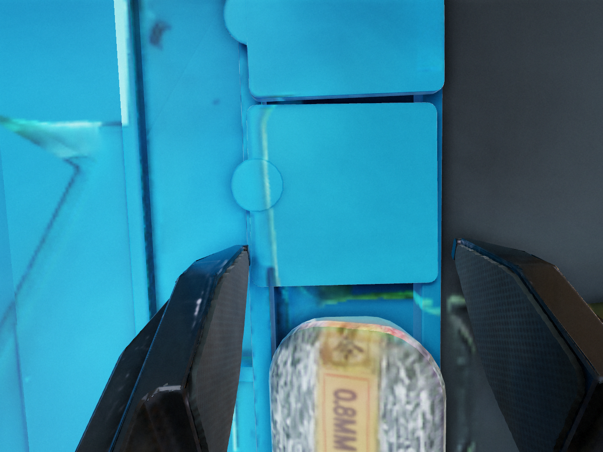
The camera is separated from the surface at (418,108) by 4.4 inches.
The camera is separated from the surface at (335,140) by 4.4 inches.
The camera is separated from the surface at (147,348) by 3.0 inches.
